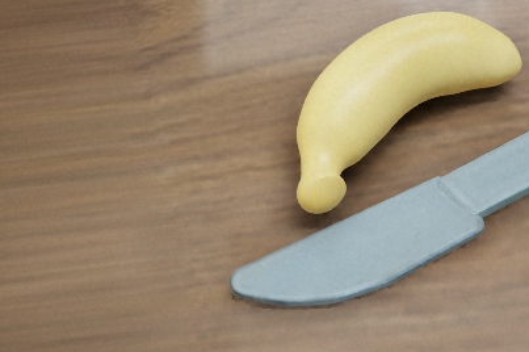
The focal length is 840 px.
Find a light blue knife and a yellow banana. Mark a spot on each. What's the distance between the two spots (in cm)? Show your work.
Light blue knife: pixel (352, 269), depth ≈ 17.1 cm
Yellow banana: pixel (397, 62), depth ≈ 18.4 cm
Difference across the image ≈ 4.5 cm
Depth difference = 18.4 - 17.1 = 1.3 cm
Straight-line distance = sqrt(difference across the image^2 + depth difference^2) = sqrt(4.5^2 + 1.3^2) = 4.7 cm
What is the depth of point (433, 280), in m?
0.17
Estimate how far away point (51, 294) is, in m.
0.17
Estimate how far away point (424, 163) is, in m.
0.19
